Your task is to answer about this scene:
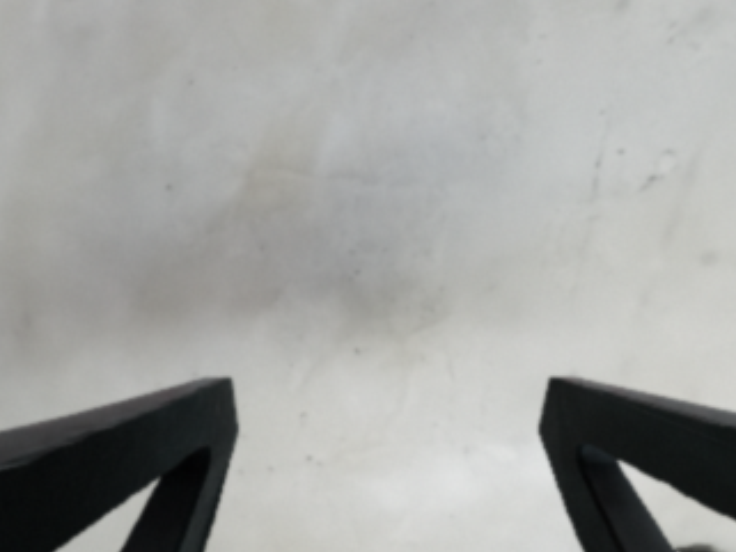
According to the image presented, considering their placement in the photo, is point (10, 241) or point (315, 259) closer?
point (315, 259)

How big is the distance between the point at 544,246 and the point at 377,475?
11.5 centimetres

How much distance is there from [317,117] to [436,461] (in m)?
0.15

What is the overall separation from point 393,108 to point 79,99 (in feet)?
0.49

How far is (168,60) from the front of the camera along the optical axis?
0.598 feet

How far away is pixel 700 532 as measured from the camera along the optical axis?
0.12 m

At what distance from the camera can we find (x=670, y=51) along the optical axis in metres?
0.14

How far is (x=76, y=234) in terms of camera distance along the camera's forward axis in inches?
7.36

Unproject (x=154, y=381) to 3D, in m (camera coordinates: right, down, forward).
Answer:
(-0.104, 0.053, 0.173)

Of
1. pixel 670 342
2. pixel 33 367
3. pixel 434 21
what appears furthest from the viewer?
pixel 33 367

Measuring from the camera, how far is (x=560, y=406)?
0.228 ft

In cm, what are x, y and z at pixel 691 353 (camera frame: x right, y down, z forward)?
(11.6, 3.0, 13.1)

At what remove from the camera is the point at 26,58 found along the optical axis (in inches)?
7.82

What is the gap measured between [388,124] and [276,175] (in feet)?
0.17

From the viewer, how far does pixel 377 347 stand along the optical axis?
6.03 inches

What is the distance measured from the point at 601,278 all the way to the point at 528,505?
0.304 feet

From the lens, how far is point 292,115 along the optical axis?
0.553 ft

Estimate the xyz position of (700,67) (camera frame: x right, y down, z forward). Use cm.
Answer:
(11.1, -6.6, 14.0)

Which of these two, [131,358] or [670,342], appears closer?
[670,342]

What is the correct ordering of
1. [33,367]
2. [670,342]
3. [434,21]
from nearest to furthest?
[670,342] < [434,21] < [33,367]

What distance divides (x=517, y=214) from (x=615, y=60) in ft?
0.19

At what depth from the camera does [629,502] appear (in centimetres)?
5.6

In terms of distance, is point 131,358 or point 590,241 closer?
point 590,241
